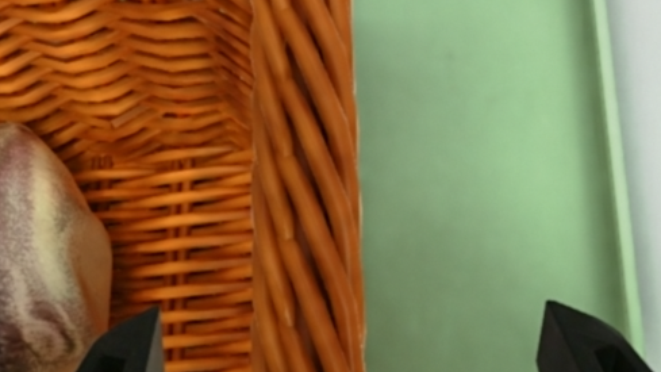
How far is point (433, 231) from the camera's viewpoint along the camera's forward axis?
0.227m

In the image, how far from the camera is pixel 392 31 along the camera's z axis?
0.241m

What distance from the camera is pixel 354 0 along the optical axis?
24.6 cm

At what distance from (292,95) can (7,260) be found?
0.295ft

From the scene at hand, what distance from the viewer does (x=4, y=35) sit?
217mm

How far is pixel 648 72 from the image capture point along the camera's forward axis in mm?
225

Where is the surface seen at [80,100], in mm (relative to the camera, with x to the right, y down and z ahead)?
(-62, -21, 233)

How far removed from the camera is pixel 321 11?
5.90 inches

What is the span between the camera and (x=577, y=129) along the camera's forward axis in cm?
22.2

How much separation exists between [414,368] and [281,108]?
94mm

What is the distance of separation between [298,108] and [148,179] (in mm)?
102

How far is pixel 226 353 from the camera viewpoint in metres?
0.222

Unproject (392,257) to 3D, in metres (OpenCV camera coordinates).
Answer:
(0.015, 0.017, 0.228)

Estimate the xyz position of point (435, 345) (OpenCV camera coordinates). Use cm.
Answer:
(2.4, 3.6, 22.1)

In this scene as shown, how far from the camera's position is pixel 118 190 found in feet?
0.789
